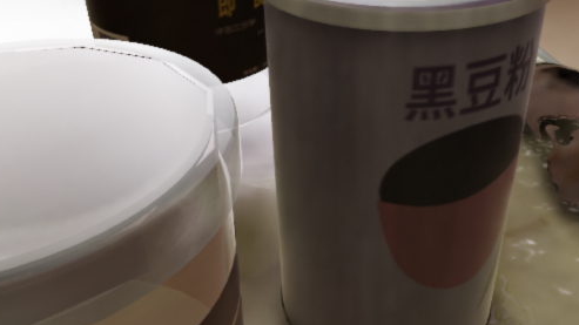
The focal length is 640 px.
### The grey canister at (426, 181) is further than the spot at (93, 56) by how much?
1.8 inches.

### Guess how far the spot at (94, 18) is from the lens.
16.6 inches.

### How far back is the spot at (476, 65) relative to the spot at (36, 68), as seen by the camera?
1.3 inches.

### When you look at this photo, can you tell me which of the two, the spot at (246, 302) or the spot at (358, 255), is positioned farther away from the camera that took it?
The spot at (246, 302).

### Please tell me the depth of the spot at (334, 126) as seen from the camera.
8.4 inches.

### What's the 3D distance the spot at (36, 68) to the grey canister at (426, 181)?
5.0 inches.

